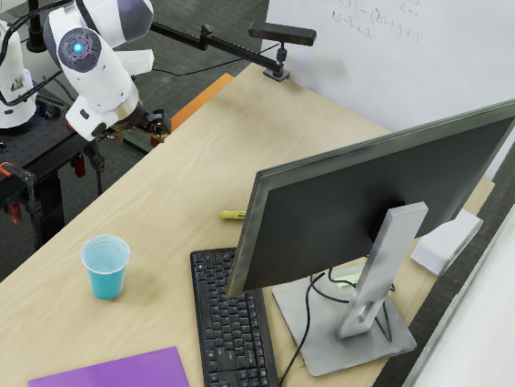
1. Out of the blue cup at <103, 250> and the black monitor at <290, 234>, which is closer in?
the black monitor
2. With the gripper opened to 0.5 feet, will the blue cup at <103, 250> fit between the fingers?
yes
